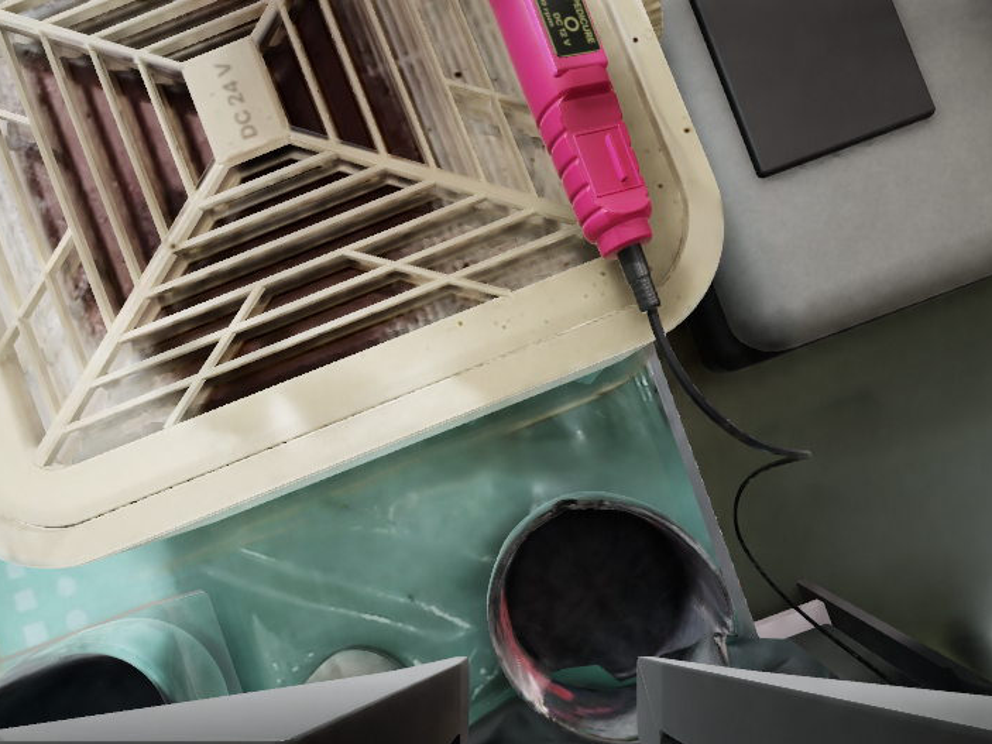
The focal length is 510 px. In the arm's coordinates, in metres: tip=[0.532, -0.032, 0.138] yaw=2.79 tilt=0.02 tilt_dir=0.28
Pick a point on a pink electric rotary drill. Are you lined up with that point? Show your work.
Pink electric rotary drill: at (584, 130)
Where the gripper would land: (534, 544)
Offset right in the image ~ 0.010 m
Offset up in the image ~ 0.121 m
Image right, in the arm's axes = (cos(yaw), sin(yaw)) = (cos(2.79), sin(2.79)) = (-0.939, 0.344)
Image up, in the arm's axes = (-sin(yaw), cos(yaw)) = (-0.344, -0.939)
Move = offset right * image right + offset up * image up = 0.010 * (-0.939, 0.344) + 0.121 * (-0.344, -0.939) = (-0.051, -0.110) m
Target = tip + move = (0.532, -0.032) + (-0.051, -0.110) = (0.481, -0.142) m
Distance to move = sqrt((-0.051)**2 + (-0.110)**2) = 0.121 m
Lined up (within 0.02 m)? 0.121 >= 0.02, so no
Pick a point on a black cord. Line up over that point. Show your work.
Black cord: at (723, 421)
Where the gripper would land: (534, 544)
Offset right in the image ~ 0.047 m
Offset up in the image ~ 0.050 m
Image right, in the arm's axes = (cos(yaw), sin(yaw)) = (cos(2.79), sin(2.79)) = (-0.939, 0.344)
Image up, in the arm's axes = (-sin(yaw), cos(yaw)) = (-0.344, -0.939)
Move = offset right * image right + offset up * image up = 0.047 * (-0.939, 0.344) + 0.050 * (-0.344, -0.939) = (-0.061, -0.031) m
Target = tip + move = (0.532, -0.032) + (-0.061, -0.031) = (0.471, -0.063) m
Distance to move = sqrt((-0.061)**2 + (-0.031)**2) = 0.068 m
Lined up already (within 0.02 m)? 0.068 >= 0.02, so no
